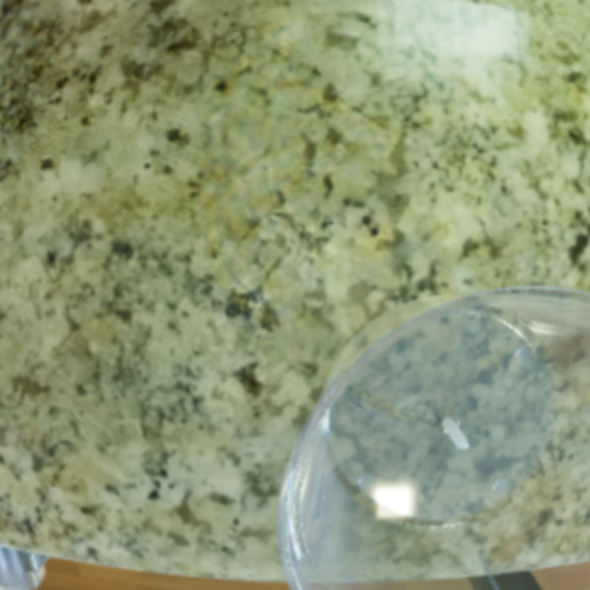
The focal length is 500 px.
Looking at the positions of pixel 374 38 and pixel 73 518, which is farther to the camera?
pixel 73 518

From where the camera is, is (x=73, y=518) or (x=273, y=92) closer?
(x=273, y=92)

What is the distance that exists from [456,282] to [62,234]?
0.19 m

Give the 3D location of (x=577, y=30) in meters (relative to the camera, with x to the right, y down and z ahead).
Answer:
(0.139, -0.140, 0.206)

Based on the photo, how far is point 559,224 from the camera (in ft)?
0.70

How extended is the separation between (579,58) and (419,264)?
138mm

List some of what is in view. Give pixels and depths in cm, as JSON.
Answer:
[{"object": "clear food processor bowl", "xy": [439, 439], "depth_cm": 22.0}]

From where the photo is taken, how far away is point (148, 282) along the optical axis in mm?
232

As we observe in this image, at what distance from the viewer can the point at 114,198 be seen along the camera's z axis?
0.23 meters

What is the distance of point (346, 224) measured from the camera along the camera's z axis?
22.3cm

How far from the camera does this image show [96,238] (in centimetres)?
23.2

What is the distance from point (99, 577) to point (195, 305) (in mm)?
1398

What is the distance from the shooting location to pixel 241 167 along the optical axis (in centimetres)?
22.5

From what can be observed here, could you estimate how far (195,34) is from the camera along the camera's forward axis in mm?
222

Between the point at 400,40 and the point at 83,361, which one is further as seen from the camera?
the point at 83,361

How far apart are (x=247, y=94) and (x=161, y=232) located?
7.5 centimetres

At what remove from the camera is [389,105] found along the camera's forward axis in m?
0.22

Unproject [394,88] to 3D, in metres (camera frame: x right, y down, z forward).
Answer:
(0.044, -0.096, 0.217)
